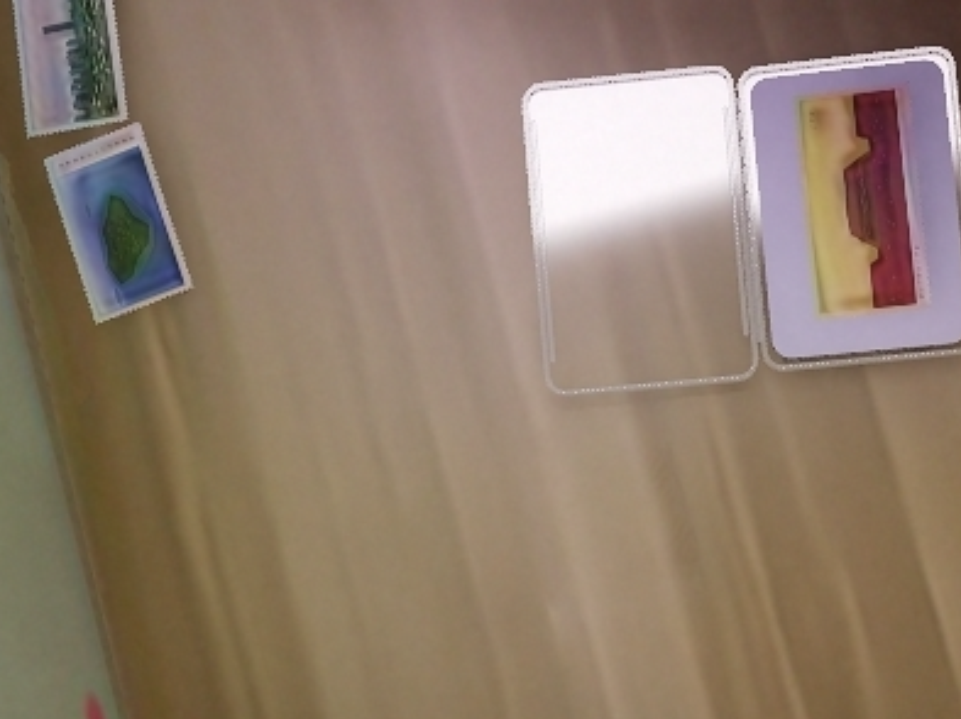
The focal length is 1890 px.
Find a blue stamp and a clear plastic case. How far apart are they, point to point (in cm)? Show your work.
Blue stamp: pixel (140, 248), depth ≈ 53.3 cm
Clear plastic case: pixel (602, 196), depth ≈ 51.2 cm
Difference across the image ≈ 13.0 cm
Depth difference = 53.3 - 51.2 = 2.1 cm
Straight-line distance = √(difference across the image² + depth difference²) = √(13.0² + 2.1²) = 13.2 cm
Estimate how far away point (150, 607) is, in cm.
52.7
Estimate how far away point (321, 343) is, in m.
0.53
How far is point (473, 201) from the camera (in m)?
0.52
